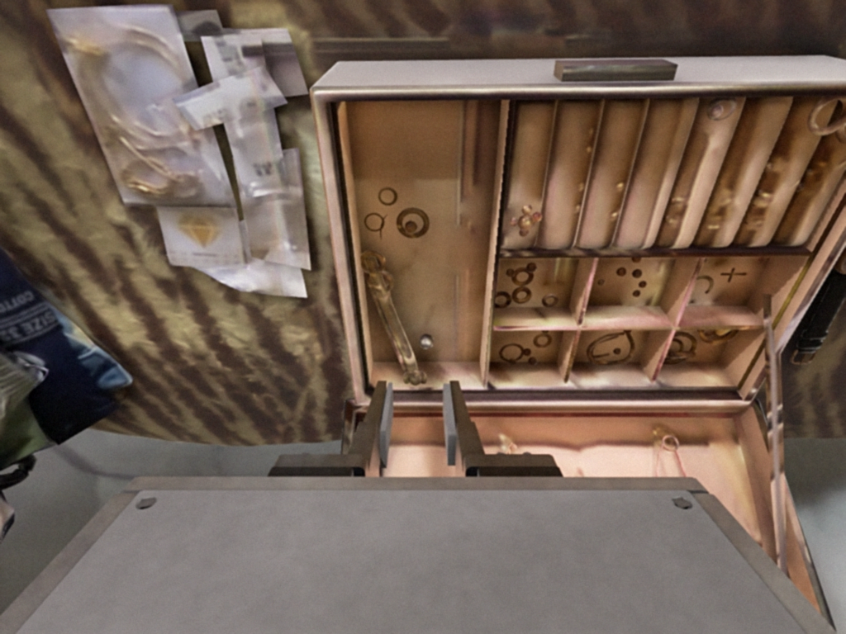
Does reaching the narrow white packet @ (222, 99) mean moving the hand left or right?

left

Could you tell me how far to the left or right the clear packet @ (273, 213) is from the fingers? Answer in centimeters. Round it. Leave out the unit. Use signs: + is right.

-7

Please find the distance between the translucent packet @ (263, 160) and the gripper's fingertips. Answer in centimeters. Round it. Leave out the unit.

13

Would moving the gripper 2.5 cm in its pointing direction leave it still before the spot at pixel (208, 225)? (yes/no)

Yes.

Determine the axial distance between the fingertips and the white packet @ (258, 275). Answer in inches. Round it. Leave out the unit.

2

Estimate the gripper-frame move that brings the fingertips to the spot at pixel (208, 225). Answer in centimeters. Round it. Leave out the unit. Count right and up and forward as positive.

(-11, 7, 4)

